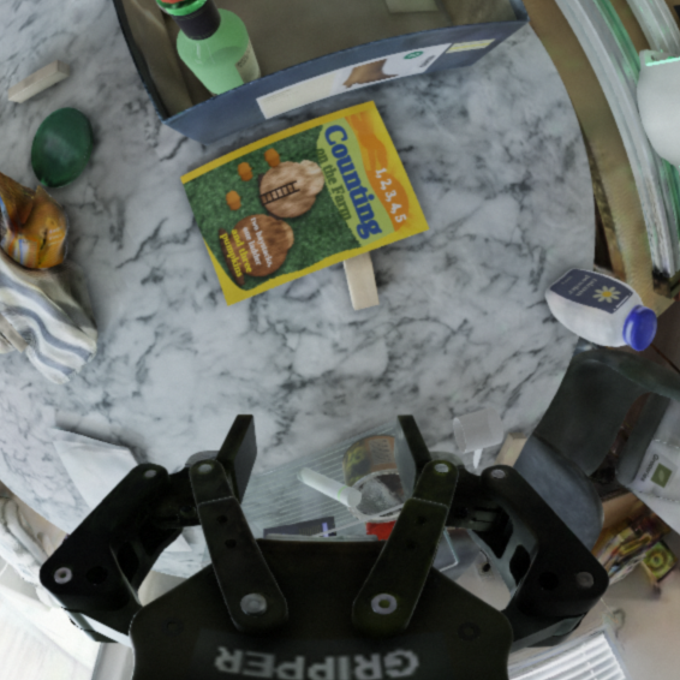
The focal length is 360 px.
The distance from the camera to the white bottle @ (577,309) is 30.2 cm.
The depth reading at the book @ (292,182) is 28.9 cm.
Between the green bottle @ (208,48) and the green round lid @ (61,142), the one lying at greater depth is the green round lid.
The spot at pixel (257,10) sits 22.7 cm from the camera.
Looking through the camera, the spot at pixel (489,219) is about 32.8 cm away.
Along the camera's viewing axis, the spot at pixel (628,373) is 53.6 cm out.
